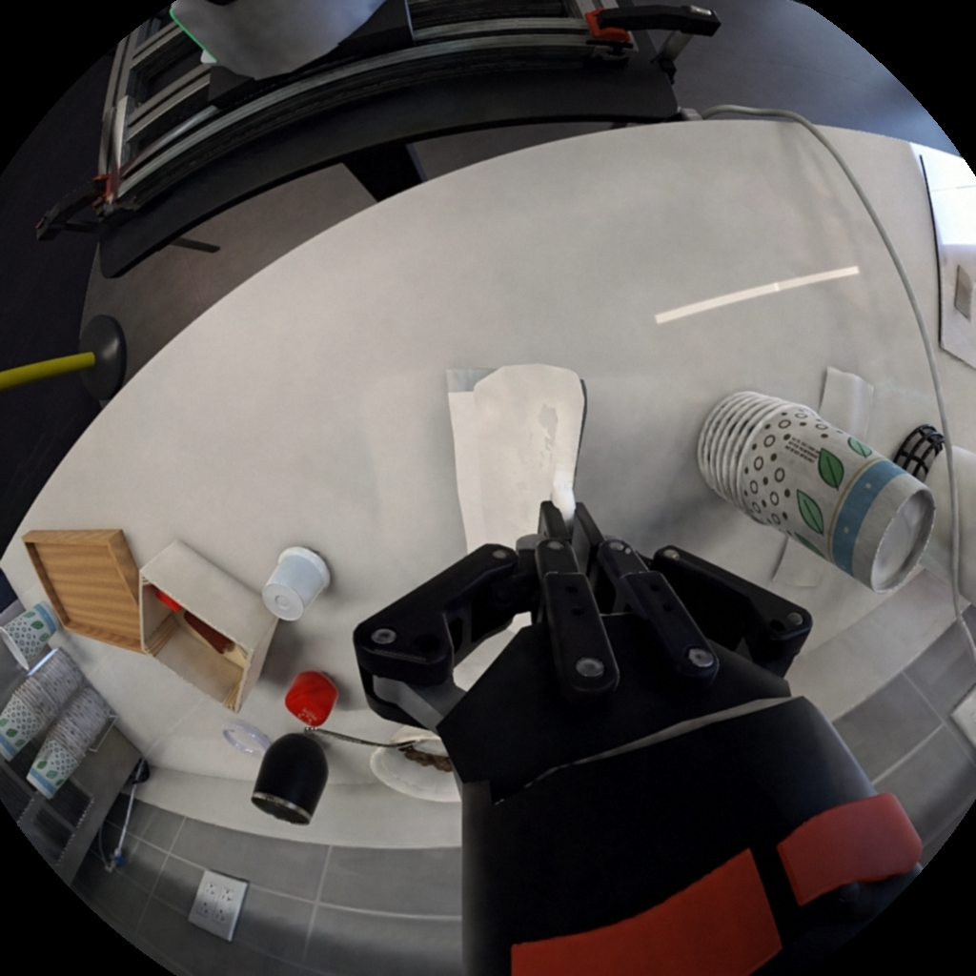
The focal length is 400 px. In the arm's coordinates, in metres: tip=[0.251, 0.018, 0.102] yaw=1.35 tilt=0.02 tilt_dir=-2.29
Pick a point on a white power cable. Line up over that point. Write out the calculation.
White power cable: at (724, 108)
Going straight down, the gripper lands at: (531, 448)
Offset right in the image ≈ 0.152 m
Offset up in the image ≈ 0.313 m
Image right, in the arm's axes = (cos(yaw), sin(yaw)) = (cos(1.35), sin(1.35)) = (0.219, 0.976)
Image up, in the arm's axes = (-sin(yaw), cos(yaw)) = (-0.976, 0.219)
Move = offset right × image right + offset up × image up = 0.152 × (0.219, 0.976) + 0.313 × (-0.976, 0.219) = (-0.272, 0.217) m
New position = tip + move = (0.251, 0.018) + (-0.272, 0.217) = (-0.021, 0.235) m
Distance to move = √((-0.272)² + 0.217²) = 0.348 m
Lined up before moving (within 0.02 m)? 0.348 ≥ 0.02, so no
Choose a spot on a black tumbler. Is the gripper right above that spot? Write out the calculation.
Black tumbler: at (292, 796)
Going straight down, the gripper lands at: (531, 448)
Offset right in the image ≈ -0.238 m
Offset up in the image ≈ -0.381 m
Image right, in the arm's axes = (cos(yaw), sin(yaw)) = (cos(1.35), sin(1.35)) = (0.219, 0.976)
Image up, in the arm's axes = (-sin(yaw), cos(yaw)) = (-0.976, 0.219)
Move = offset right × image right + offset up × image up = -0.238 × (0.219, 0.976) + (-0.381) × (-0.976, 0.219) = (0.320, -0.316) m
New position = tip + move = (0.251, 0.018) + (0.320, -0.316) = (0.571, -0.298) m
Distance to move = √(0.320² + (-0.316)²) = 0.450 m
Lined up (within 0.02 m)? 0.450 ≥ 0.02, so no
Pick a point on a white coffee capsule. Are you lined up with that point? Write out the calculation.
White coffee capsule: at (305, 576)
Going straight down, the gripper lands at: (531, 448)
Offset right in the image ≈ -0.170 m
Offset up in the image ≈ -0.101 m
Image right, in the arm's axes = (cos(yaw), sin(yaw)) = (cos(1.35), sin(1.35)) = (0.219, 0.976)
Image up, in the arm's axes = (-sin(yaw), cos(yaw)) = (-0.976, 0.219)
Move = offset right × image right + offset up × image up = -0.170 × (0.219, 0.976) + (-0.101) × (-0.976, 0.219) = (0.061, -0.188) m
New position = tip + move = (0.251, 0.018) + (0.061, -0.188) = (0.312, -0.170) m
Distance to move = √(0.061² + (-0.188)²) = 0.198 m
Lined up (within 0.02 m)? 0.198 ≥ 0.02, so no
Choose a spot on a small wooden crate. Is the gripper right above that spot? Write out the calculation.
Small wooden crate: at (223, 592)
Going straight down, the gripper lands at: (531, 448)
Offset right in the image ≈ -0.270 m
Offset up in the image ≈ -0.136 m
Image right, in the arm's axes = (cos(yaw), sin(yaw)) = (cos(1.35), sin(1.35)) = (0.219, 0.976)
Image up, in the arm's axes = (-sin(yaw), cos(yaw)) = (-0.976, 0.219)
Move = offset right × image right + offset up × image up = -0.270 × (0.219, 0.976) + (-0.136) × (-0.976, 0.219) = (0.074, -0.293) m
New position = tip + move = (0.251, 0.018) + (0.074, -0.293) = (0.325, -0.275) m
Distance to move = √(0.074² + (-0.293)²) = 0.302 m
Lined up (within 0.02 m)? 0.302 ≥ 0.02, so no
